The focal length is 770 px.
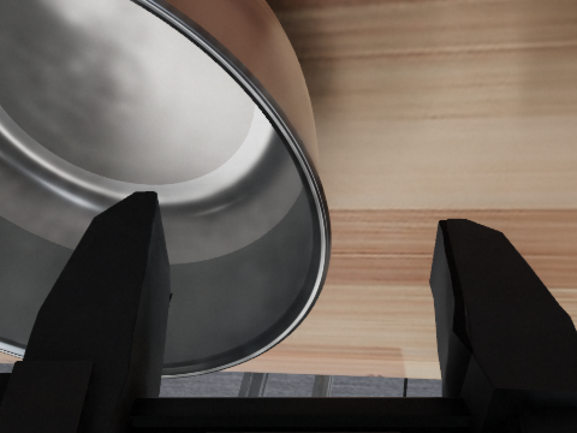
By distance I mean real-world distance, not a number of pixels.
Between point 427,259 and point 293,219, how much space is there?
4.9cm

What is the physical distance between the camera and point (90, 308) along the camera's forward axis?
0.125 meters

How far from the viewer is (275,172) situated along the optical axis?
0.192 m

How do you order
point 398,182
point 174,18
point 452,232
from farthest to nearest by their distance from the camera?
point 398,182
point 452,232
point 174,18

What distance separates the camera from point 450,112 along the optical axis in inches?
6.85

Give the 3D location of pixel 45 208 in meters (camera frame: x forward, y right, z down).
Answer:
(0.211, -0.066, -0.002)

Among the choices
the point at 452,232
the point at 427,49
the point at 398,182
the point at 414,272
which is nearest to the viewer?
the point at 452,232

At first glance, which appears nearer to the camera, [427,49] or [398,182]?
[427,49]

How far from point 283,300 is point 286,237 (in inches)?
0.72

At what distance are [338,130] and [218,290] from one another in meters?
0.050

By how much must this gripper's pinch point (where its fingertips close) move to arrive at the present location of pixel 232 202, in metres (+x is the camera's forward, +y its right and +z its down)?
(0.051, -0.017, -0.010)

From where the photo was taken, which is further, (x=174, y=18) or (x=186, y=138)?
(x=186, y=138)

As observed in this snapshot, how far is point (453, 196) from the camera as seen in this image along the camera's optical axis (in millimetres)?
192

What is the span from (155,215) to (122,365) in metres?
0.033

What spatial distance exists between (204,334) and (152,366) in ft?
0.174

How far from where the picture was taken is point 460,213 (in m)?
0.195

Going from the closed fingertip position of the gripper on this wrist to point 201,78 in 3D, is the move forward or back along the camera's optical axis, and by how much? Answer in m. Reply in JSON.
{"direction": "forward", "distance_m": 0.027}

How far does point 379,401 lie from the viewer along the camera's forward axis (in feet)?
0.395

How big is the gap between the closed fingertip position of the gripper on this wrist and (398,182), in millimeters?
49

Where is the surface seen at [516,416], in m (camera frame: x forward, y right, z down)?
(0.111, 0.033, 0.029)

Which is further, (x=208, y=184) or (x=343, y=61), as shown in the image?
(x=208, y=184)

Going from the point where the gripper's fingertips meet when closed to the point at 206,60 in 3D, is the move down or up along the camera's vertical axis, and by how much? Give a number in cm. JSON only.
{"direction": "up", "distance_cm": 4.1}

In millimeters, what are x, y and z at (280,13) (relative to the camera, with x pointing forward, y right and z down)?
(165, -2, -43)

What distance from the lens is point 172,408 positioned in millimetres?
120

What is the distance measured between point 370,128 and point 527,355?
0.082 m

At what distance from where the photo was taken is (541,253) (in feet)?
0.656

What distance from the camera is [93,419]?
0.112 metres
